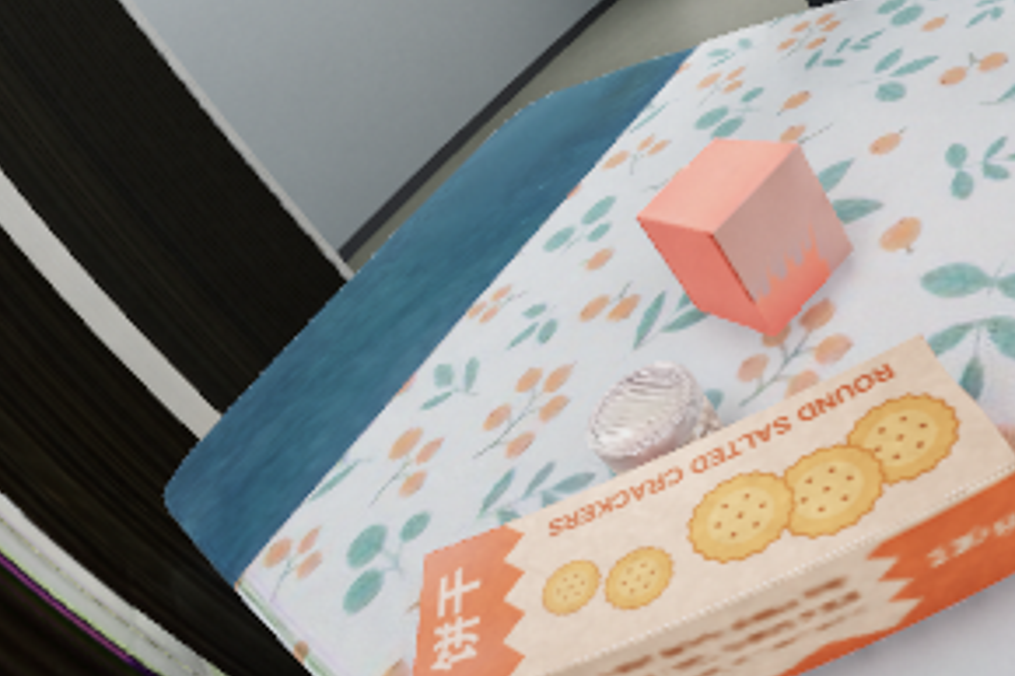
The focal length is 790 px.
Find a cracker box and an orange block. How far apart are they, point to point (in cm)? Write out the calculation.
Cracker box: at (834, 572), depth ≈ 20.8 cm
Orange block: at (747, 232), depth ≈ 36.5 cm
Difference in the image plane ≈ 10.5 cm
Depth difference = 36.5 - 20.8 = 15.7 cm
Distance = sqrt(difference in the image plane^2 + depth difference^2) = sqrt(10.5^2 + 15.7^2) = 18.9 cm
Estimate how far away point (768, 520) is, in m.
0.231
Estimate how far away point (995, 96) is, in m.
0.421
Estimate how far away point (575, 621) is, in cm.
24.2
